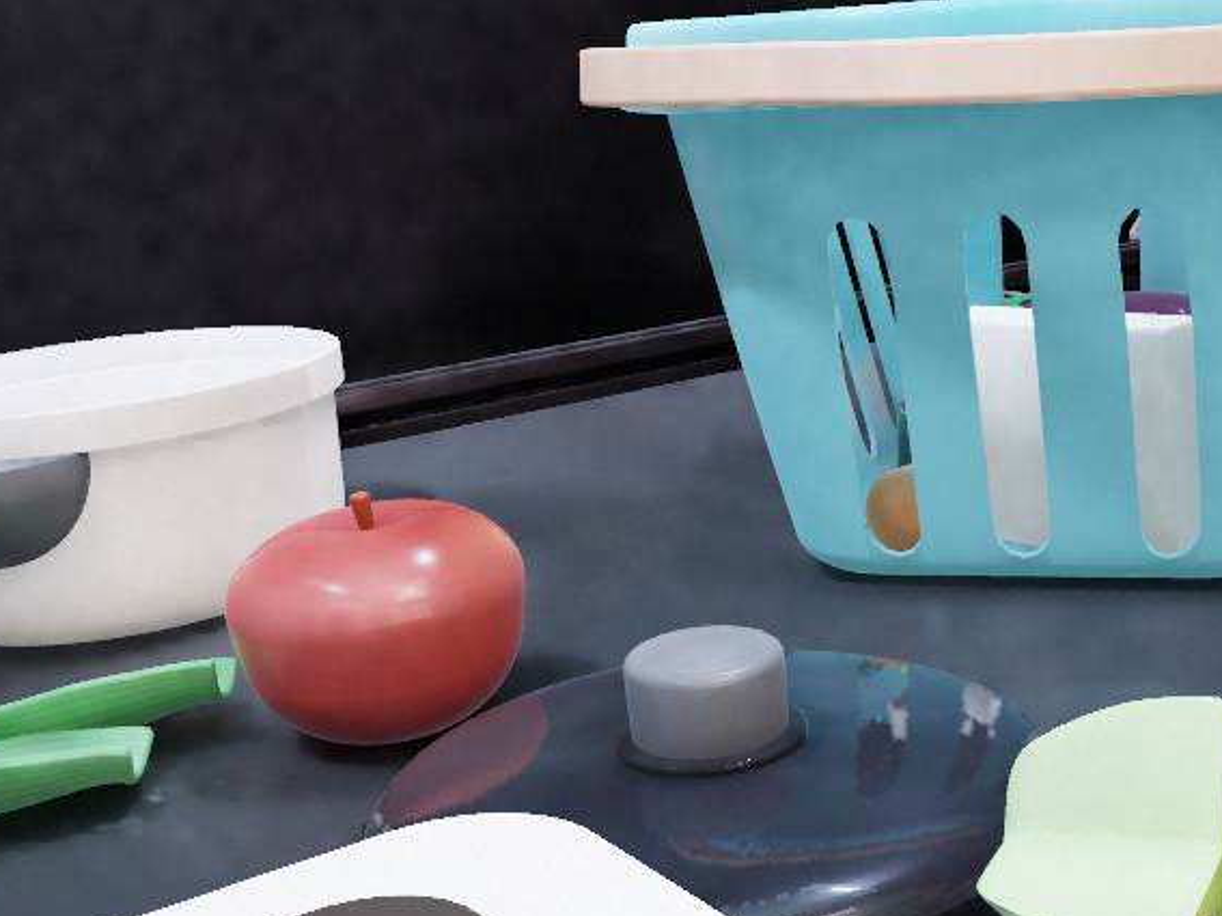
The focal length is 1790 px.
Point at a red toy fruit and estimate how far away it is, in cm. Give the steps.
Location: (406, 587)
Edge pixels: (251, 685), (519, 551)
Apparent size = sqrt((519 - 251)^2 + (685 - 551)^2) = 300 px
Actual size: about 5.4 cm
Distance from the camera = focal length * actual size / apparent size = 1790 * 5.4 / 300 = 32.2 cm
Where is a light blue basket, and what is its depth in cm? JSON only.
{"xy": [1009, 95], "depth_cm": 32.4}
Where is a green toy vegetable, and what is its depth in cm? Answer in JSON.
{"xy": [67, 766], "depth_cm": 30.9}
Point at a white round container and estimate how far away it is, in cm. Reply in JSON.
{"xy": [42, 447], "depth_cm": 39.4}
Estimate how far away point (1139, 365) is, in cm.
39.3
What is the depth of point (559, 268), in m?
0.672
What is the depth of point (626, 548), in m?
0.459
